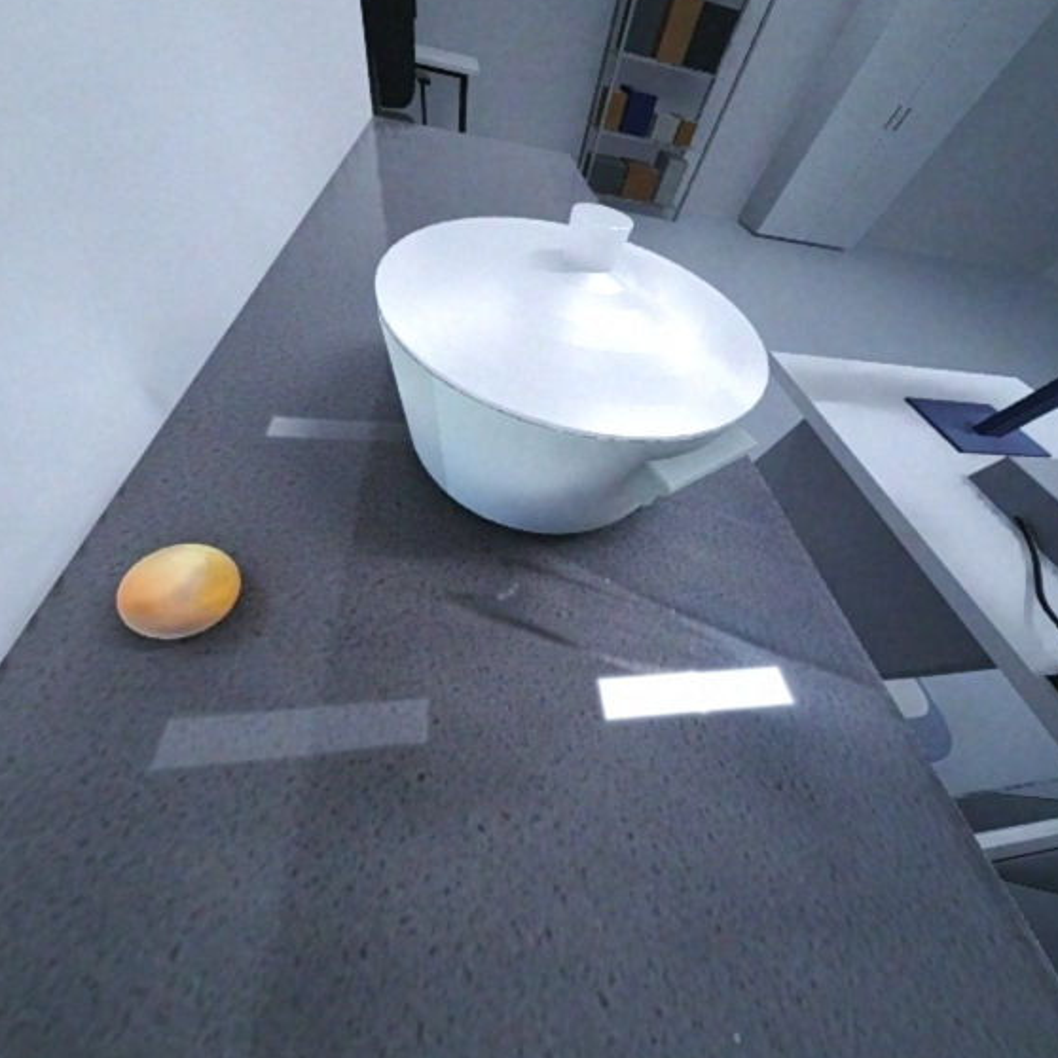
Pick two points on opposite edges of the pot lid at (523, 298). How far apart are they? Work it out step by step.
Real span ≈ 24.5 cm
Edge pixels: (387, 253), (767, 380)
Span in the image = √((767 - 387)² + (380 - 253)²) = 401 px
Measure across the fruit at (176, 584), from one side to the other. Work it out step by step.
Real span ≈ 4.8 cm
Edge pixels: (167, 548), (189, 634)
Span in the image = √((189 - 167)² + (634 - 548)²) = 89 px
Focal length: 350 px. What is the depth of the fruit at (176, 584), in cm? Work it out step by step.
Distance from the camera = focal length × real span / span in the image = 350 × 4.8 / 89 = 18.9 cm
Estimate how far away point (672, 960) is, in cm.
16.3
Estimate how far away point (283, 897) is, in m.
0.156
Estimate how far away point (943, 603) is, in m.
0.560
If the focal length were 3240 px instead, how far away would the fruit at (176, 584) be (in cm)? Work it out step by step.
Distance from the camera = focal length × real span / span in the image = 3240 × 4.8 / 89 = 174.7 cm
